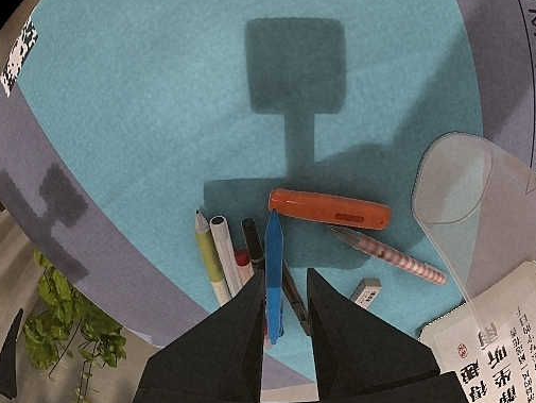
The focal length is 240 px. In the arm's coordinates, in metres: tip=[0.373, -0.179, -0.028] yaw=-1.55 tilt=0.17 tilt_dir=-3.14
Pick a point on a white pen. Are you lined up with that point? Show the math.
White pen: pixel (226, 254)
Where the gripper would land: (283, 228)
Error right in the picture ~ -0.037 m
Error up in the picture ~ -0.011 m
Picture right, in the arm's axes = (cos(yaw), sin(yaw)) = (cos(-1.55), sin(-1.55)) = (0.021, -1.000)
Picture up, in the arm's axes = (-sin(yaw), cos(yaw)) = (1.000, 0.021)
Move = error right * picture right + error up * picture up = -0.037 * (0.021, -1.000) + (-0.011) * (1.000, 0.021) = (-0.012, 0.037) m
Goal = tip + move = (0.373, -0.179) + (-0.012, 0.037) = (0.361, -0.142) m
Distance to move = sqrt((-0.012)**2 + 0.037**2) = 0.039 m
Lined up (within 0.02 m)? 0.039 >= 0.02, so no
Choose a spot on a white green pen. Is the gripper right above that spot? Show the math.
White green pen: pixel (202, 228)
Where the gripper would land: (283, 228)
Error right in the picture ~ -0.048 m
Error up in the picture ~ 0.010 m
Picture right, in the arm's axes = (cos(yaw), sin(yaw)) = (cos(-1.55), sin(-1.55)) = (0.021, -1.000)
Picture up, in the arm's axes = (-sin(yaw), cos(yaw)) = (1.000, 0.021)
Move = error right * picture right + error up * picture up = -0.048 * (0.021, -1.000) + 0.010 * (1.000, 0.021) = (0.009, 0.048) m
Goal = tip + move = (0.373, -0.179) + (0.009, 0.048) = (0.382, -0.131) m
Distance to move = sqrt(0.009**2 + 0.048**2) = 0.049 m
Lined up (within 0.02 m)? 0.049 >= 0.02, so no
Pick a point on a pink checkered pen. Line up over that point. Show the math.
Pink checkered pen: pixel (405, 263)
Where the gripper would land: (283, 228)
Error right in the picture ~ 0.089 m
Error up in the picture ~ -0.028 m
Picture right, in the arm's axes = (cos(yaw), sin(yaw)) = (cos(-1.55), sin(-1.55)) = (0.021, -1.000)
Picture up, in the arm's axes = (-sin(yaw), cos(yaw)) = (1.000, 0.021)
Move = error right * picture right + error up * picture up = 0.089 * (0.021, -1.000) + (-0.028) * (1.000, 0.021) = (-0.026, -0.090) m
Goal = tip + move = (0.373, -0.179) + (-0.026, -0.090) = (0.347, -0.269) m
Distance to move = sqrt((-0.026)**2 + (-0.090)**2) = 0.094 m
Already lined up (within 0.02 m)? 0.094 >= 0.02, so no
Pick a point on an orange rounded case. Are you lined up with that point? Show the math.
Orange rounded case: pixel (315, 206)
Where the gripper would land: (283, 228)
Error right in the picture ~ 0.016 m
Error up in the picture ~ 0.024 m
Picture right, in the arm's axes = (cos(yaw), sin(yaw)) = (cos(-1.55), sin(-1.55)) = (0.021, -1.000)
Picture up, in the arm's axes = (-sin(yaw), cos(yaw)) = (1.000, 0.021)
Move = error right * picture right + error up * picture up = 0.016 * (0.021, -1.000) + 0.024 * (1.000, 0.021) = (0.024, -0.015) m
Goal = tip + move = (0.373, -0.179) + (0.024, -0.015) = (0.397, -0.194) m
Distance to move = sqrt(0.024**2 + (-0.015)**2) = 0.028 m
Lined up (within 0.02 m)? 0.028 >= 0.02, so no
